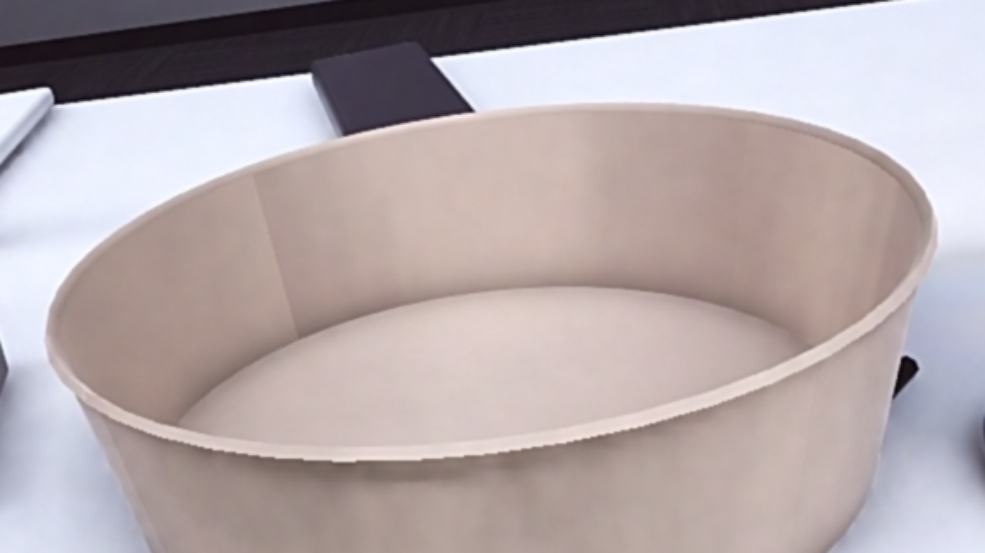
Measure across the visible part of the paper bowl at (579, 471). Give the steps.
Physical size ≈ 14.5 cm
Edges: (99, 444), (905, 337)
Size in the image = √((905 − 99)² + (444 − 337)²) = 813 px
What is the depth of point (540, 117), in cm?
36.5
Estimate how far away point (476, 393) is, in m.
0.330
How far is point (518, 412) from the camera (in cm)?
31.8
